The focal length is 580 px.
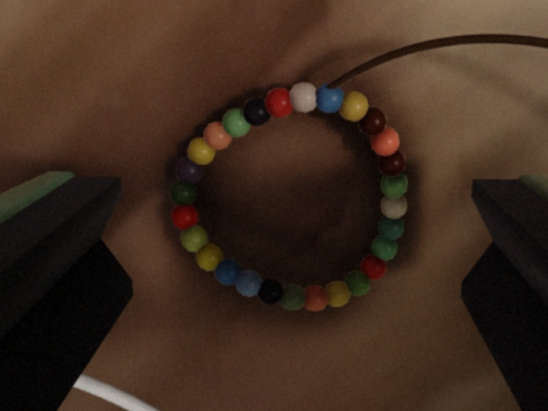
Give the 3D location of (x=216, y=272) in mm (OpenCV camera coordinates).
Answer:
(-11, 13, 113)

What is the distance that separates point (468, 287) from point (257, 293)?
4.1cm

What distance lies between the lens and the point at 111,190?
91 millimetres

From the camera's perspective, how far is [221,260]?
114 millimetres

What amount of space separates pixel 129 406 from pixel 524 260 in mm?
98

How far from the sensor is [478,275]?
93 mm

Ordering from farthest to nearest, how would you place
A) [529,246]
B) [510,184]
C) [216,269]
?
[216,269], [510,184], [529,246]

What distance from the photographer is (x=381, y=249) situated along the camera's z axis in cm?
11.5

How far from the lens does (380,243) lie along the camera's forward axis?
11.5 centimetres

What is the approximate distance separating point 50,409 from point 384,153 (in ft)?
0.227

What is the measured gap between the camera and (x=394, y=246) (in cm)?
11.5

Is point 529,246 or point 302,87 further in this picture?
point 302,87

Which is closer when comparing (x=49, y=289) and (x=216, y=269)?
(x=49, y=289)

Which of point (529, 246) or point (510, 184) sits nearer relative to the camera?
point (529, 246)

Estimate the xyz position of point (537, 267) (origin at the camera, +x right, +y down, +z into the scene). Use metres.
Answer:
(0.030, 0.007, 0.064)

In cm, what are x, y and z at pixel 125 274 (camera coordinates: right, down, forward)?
(-2.5, 1.2, 10.0)

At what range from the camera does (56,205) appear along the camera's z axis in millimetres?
81

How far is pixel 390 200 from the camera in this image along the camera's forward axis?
11.3cm

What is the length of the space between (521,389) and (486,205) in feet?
0.091

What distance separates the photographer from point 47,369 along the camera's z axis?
0.072 metres

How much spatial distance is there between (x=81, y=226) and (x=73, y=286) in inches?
0.43

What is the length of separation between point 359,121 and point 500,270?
0.120ft

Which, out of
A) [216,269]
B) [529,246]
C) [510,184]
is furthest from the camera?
[216,269]
